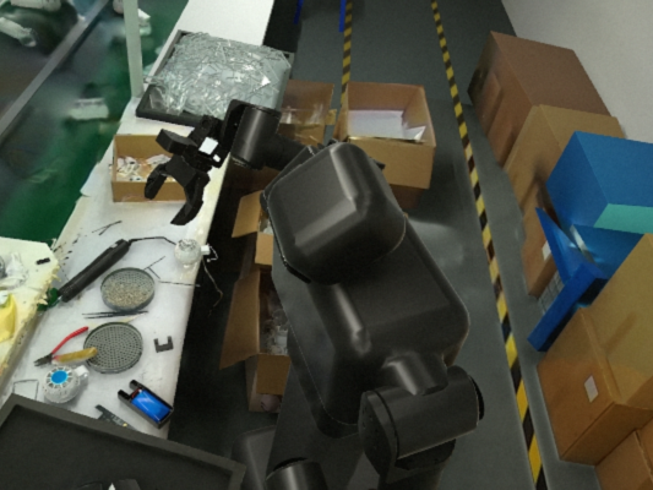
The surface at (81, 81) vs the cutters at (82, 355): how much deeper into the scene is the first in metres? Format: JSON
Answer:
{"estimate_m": 0.74}
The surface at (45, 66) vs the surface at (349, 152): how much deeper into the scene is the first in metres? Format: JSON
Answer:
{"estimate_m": 1.15}
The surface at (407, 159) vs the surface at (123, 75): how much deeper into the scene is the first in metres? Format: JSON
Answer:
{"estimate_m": 0.66}
